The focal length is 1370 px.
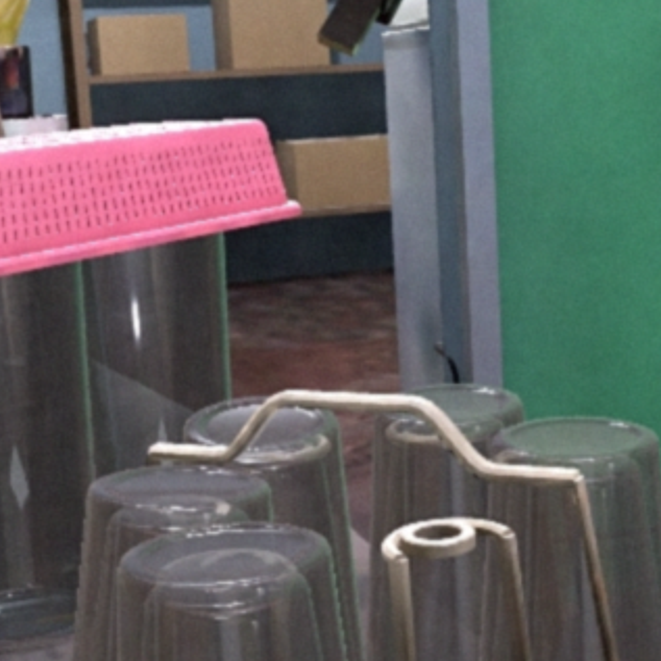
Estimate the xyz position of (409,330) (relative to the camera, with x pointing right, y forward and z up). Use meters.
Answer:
(0.133, 2.299, 0.000)

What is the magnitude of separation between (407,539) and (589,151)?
1396mm

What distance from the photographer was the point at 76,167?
2.132 feet

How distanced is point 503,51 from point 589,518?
1.325 meters

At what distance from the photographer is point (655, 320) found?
1.775 m

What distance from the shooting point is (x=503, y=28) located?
1.653 meters

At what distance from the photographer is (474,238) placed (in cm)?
165.0

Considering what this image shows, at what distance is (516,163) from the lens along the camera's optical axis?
1685mm

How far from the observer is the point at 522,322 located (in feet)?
5.645

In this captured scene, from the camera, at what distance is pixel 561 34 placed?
5.498ft

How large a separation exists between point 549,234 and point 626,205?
113mm

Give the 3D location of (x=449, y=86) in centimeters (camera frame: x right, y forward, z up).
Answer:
(14.3, 164.6, 29.4)

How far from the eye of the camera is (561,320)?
173.6 centimetres

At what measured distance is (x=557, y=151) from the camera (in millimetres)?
1698

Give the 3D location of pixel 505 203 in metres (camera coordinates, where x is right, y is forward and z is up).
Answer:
(0.217, 1.689, 0.158)
